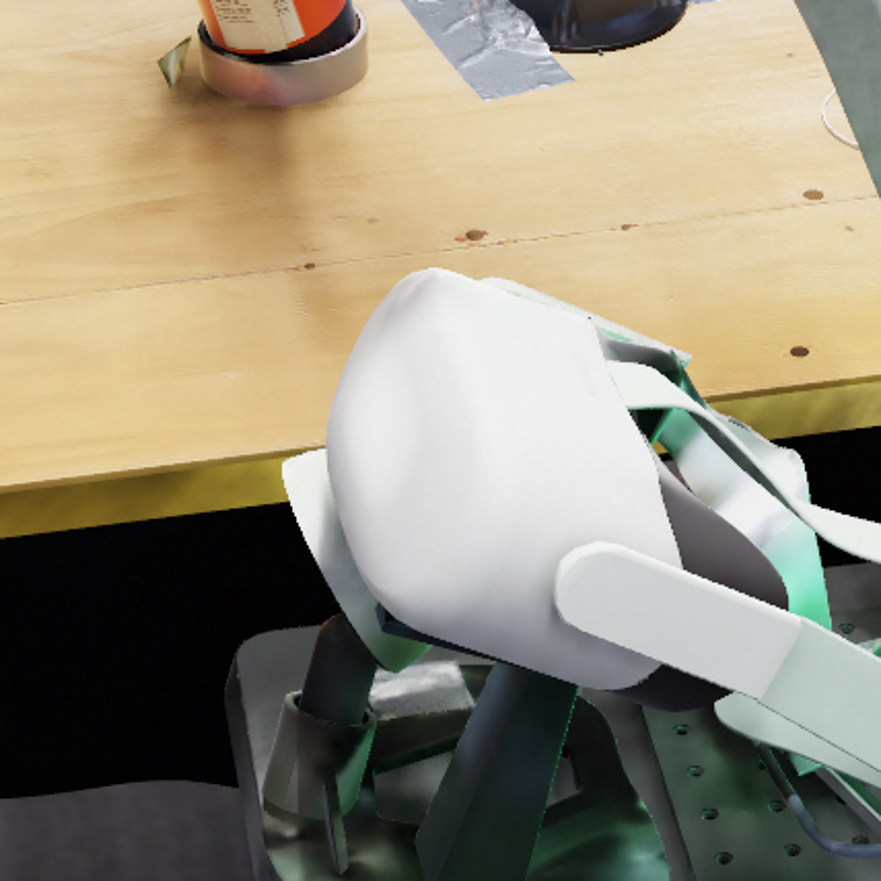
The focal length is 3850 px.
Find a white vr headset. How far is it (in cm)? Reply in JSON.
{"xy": [632, 571], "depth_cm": 125.5}
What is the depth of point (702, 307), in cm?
170.7
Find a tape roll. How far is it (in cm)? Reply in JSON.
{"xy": [221, 79], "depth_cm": 187.7}
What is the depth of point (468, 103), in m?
1.865
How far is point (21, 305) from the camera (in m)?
1.737
